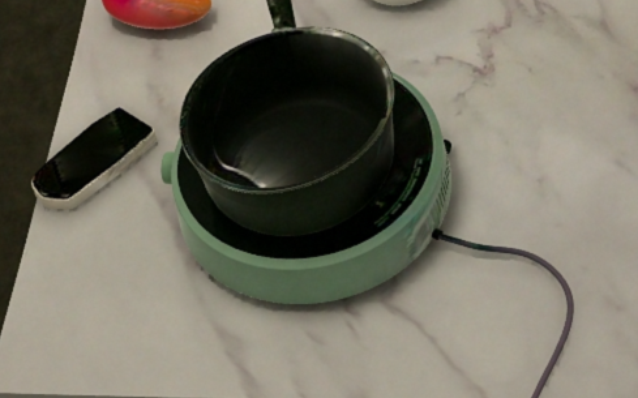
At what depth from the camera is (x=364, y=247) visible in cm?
232.5

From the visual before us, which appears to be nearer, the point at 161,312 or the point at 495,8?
the point at 161,312

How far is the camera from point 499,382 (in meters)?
2.28

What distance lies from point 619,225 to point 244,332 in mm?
372

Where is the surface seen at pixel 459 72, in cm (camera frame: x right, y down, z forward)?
(14.4, -12.9, 252.5)

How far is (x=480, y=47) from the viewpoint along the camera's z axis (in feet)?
8.34

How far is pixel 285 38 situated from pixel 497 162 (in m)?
0.25

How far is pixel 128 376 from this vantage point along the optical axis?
92.63 inches

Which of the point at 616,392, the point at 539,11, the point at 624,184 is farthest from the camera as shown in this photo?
the point at 539,11

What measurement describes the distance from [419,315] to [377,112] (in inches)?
8.08

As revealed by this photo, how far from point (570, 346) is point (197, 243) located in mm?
371

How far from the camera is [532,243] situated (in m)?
2.38

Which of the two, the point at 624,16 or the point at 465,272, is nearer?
the point at 465,272

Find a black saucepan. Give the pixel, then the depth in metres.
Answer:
[308, 144], 2.406 metres

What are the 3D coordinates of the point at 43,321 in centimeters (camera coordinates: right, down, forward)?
(-26.7, 11.9, 240.9)

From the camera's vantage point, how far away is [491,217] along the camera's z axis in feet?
7.89

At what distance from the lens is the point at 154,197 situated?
2.48 meters

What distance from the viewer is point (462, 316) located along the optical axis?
2336 mm
